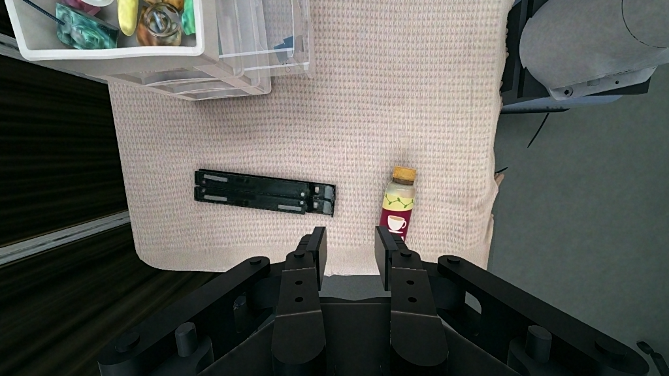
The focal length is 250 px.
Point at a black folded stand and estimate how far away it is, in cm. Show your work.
Location: (255, 196)
Edges: (195, 184), (335, 201)
Span in the image = √((335 - 195)² + (201 - 184)²) = 141 px
Actual span ≈ 27.1 cm
Distance from the camera = focal length × actual span / span in the image = 250 × 27.1 / 141 = 48.0 cm
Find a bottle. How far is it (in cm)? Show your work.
Location: (397, 192)
Edges: (382, 205), (411, 212)
Span in the image = √((411 - 382)² + (212 - 205)²) = 30 px
Actual span ≈ 5.2 cm
Distance from the camera = focal length × actual span / span in the image = 250 × 5.2 / 30 = 43.3 cm
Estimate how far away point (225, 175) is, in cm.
46.7
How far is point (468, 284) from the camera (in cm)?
8.9
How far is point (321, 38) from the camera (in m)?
0.426
